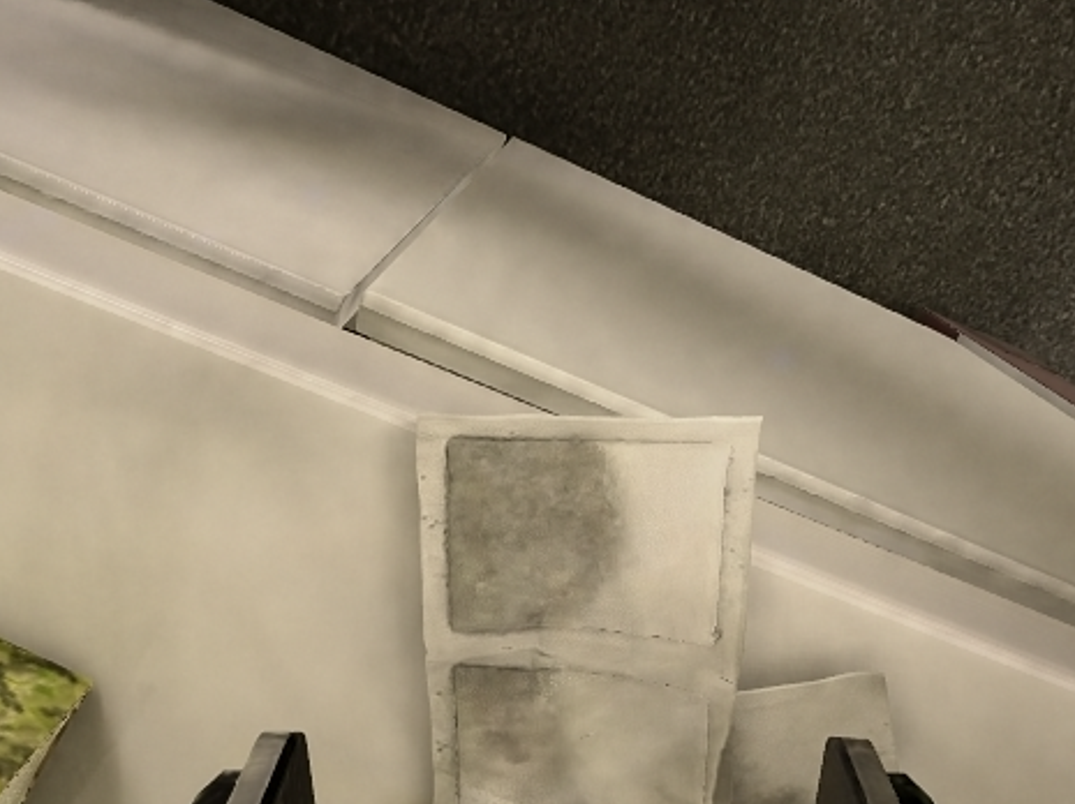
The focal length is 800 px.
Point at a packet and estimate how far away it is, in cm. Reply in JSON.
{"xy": [650, 514], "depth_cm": 18.3}
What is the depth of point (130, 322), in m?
0.17
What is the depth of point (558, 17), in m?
0.99
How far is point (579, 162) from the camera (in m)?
1.05
